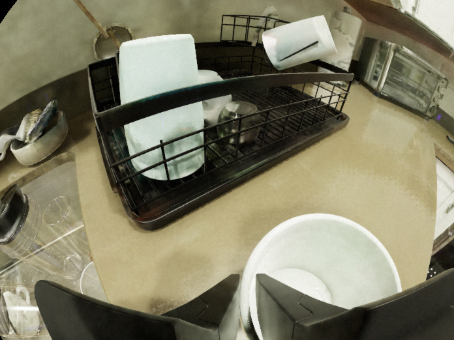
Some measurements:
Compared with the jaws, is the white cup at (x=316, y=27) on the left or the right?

Right.

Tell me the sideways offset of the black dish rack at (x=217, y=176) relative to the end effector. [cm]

2.8 centimeters left.

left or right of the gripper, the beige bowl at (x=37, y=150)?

Left.

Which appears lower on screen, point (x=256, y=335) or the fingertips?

Point (x=256, y=335).

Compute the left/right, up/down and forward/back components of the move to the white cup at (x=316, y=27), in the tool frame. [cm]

11.8 centimeters right / 29.7 centimeters up / 13.1 centimeters forward.

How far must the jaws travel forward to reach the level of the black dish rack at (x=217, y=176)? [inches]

Approx. 5.4 inches.

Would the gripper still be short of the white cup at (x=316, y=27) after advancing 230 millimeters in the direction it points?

No.

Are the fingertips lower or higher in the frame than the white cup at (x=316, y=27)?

Lower.

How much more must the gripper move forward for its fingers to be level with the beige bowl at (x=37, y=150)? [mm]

Approx. 105 millimeters.

